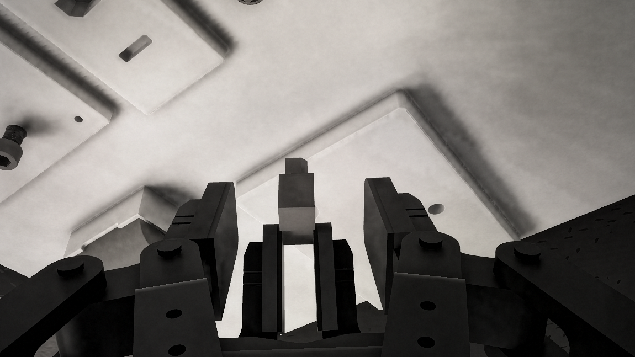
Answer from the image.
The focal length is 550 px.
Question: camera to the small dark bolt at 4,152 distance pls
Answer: about 9.4 inches

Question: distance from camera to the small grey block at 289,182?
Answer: about 7.5 inches

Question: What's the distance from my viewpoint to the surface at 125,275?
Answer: about 4.5 inches

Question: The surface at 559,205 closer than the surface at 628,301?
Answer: no

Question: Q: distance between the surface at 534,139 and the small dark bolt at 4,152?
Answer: about 10.0 inches

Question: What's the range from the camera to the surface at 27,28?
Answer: about 8.9 inches

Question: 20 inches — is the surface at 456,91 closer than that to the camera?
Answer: yes

